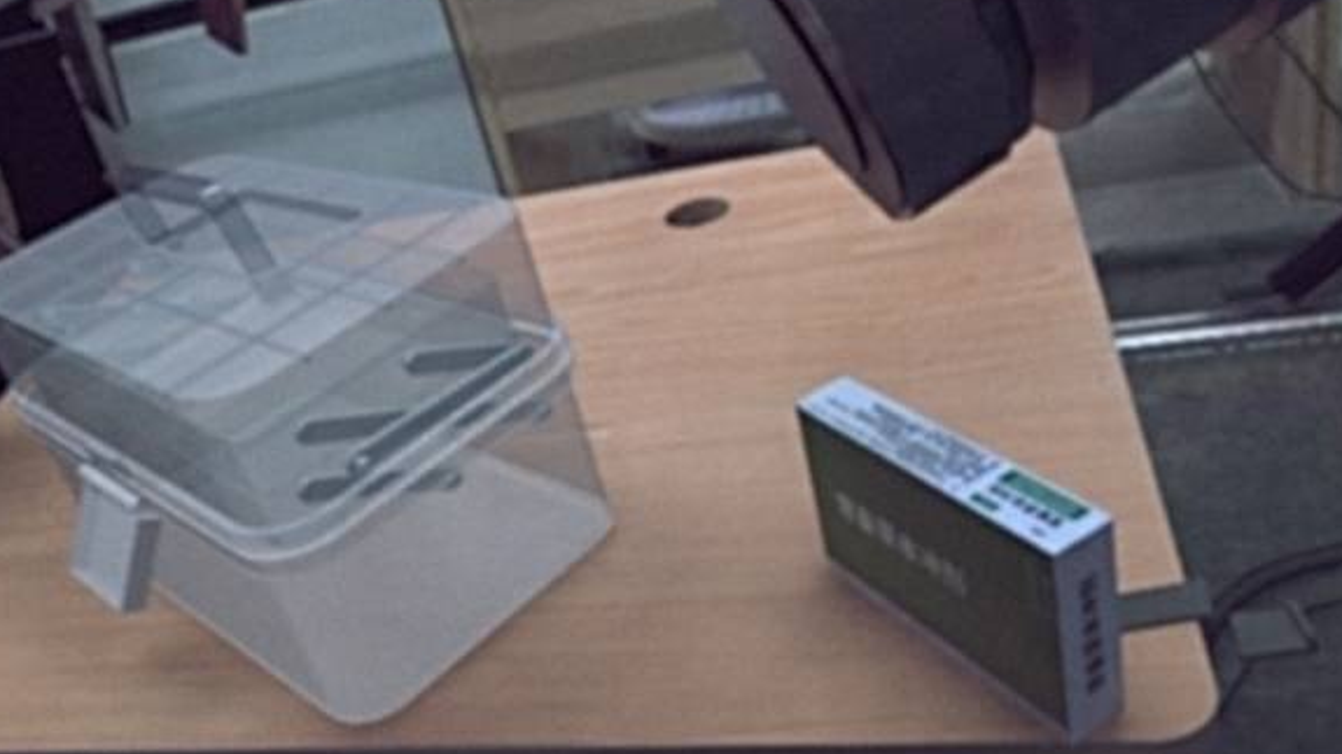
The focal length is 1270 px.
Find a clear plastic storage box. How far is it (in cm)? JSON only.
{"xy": [327, 355], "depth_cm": 50.5}
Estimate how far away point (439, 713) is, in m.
0.564
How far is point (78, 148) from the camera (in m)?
2.001
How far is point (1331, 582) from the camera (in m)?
1.243
